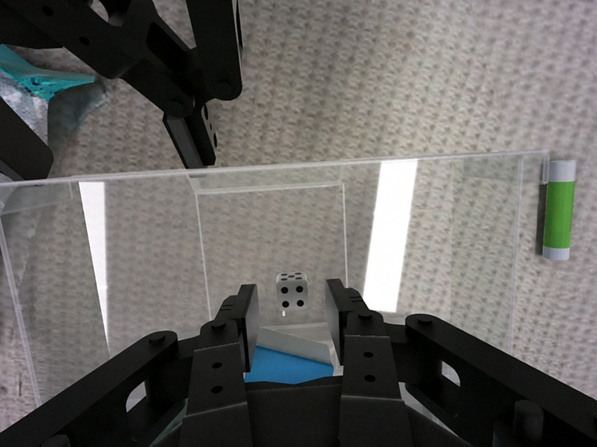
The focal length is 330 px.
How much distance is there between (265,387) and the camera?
81mm

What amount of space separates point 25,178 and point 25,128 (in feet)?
0.073

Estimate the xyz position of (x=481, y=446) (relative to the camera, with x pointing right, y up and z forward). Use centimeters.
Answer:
(4.7, -5.7, 8.3)

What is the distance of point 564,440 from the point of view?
6.5cm

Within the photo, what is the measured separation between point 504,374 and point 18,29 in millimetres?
155

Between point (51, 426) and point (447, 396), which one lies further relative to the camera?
point (447, 396)

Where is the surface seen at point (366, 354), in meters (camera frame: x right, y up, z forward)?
(0.017, -0.033, 0.082)

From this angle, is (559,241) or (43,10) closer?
(43,10)

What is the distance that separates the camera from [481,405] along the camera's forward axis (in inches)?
3.22

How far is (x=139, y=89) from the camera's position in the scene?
0.107 m

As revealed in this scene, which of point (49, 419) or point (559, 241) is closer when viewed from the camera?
point (49, 419)

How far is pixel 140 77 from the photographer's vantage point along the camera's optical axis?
0.338 ft

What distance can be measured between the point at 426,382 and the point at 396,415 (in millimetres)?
53

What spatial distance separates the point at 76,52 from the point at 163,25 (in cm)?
3.3

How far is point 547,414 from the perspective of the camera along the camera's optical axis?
0.219 feet

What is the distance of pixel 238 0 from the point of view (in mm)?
104

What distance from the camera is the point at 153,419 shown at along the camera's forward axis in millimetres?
96
